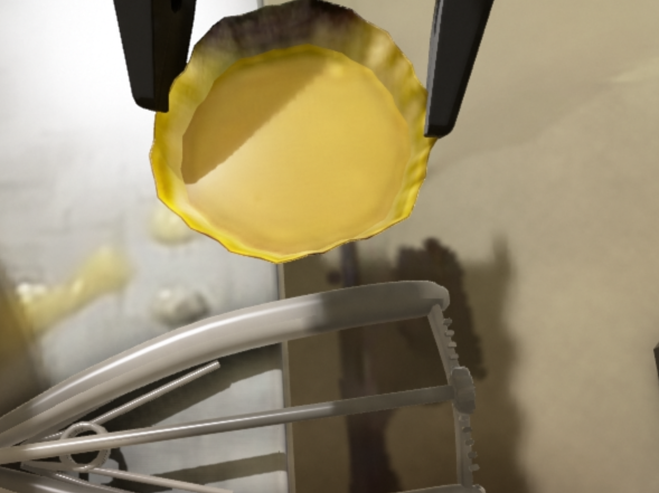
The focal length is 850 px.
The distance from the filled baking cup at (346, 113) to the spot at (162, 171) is three centimetres.
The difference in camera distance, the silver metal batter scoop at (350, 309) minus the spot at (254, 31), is eight centimetres.
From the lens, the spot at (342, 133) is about thirteen centimetres away.
